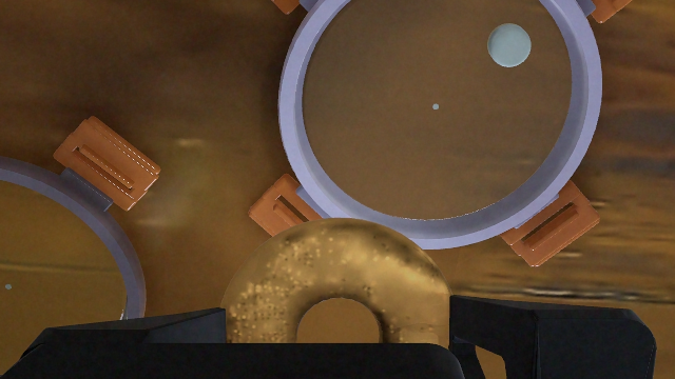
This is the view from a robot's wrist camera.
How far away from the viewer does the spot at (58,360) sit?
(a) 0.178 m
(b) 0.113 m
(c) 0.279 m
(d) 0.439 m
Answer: b
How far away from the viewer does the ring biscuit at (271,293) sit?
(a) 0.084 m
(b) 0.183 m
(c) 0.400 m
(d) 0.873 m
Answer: b
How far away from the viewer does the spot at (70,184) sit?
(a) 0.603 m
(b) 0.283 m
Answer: b
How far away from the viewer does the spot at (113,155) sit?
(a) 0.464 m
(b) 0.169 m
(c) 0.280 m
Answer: c
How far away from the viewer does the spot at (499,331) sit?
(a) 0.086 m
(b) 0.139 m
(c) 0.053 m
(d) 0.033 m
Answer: b
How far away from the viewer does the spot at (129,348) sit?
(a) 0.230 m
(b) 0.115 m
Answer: b
